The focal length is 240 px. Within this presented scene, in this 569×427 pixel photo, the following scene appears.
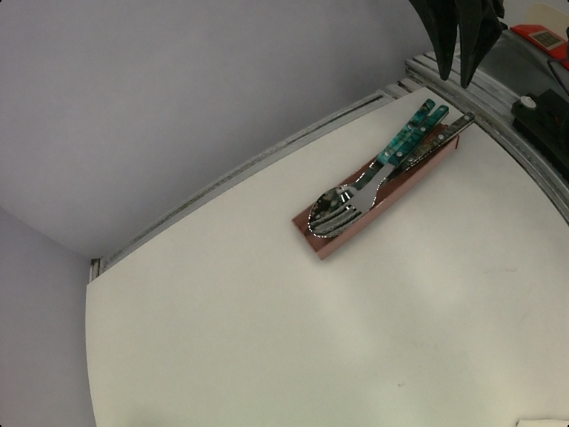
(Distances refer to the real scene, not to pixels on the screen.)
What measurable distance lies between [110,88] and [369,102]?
1.229 feet

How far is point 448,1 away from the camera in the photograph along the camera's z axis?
0.410ft

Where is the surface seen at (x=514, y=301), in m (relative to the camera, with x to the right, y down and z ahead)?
(0.202, 0.077, 0.136)

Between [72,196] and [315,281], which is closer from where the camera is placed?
[315,281]

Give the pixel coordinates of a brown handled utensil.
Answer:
(461, 123)

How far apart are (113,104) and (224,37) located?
0.168m

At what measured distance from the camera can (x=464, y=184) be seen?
0.678 feet

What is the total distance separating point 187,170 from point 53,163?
23.3 centimetres

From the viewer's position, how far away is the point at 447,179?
0.711 ft

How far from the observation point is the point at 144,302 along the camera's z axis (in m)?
0.290

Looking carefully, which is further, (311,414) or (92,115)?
(92,115)

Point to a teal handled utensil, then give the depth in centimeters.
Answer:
[367, 198], 22.1 centimeters

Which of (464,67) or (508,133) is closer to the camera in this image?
(464,67)

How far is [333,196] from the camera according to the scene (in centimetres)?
23.5

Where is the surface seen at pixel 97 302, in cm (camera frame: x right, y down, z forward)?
(-34.1, 16.2, 33.3)

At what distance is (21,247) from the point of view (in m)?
0.259

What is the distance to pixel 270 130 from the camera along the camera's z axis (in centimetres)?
37.6

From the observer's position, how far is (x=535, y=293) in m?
0.128

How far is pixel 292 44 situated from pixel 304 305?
1.050ft
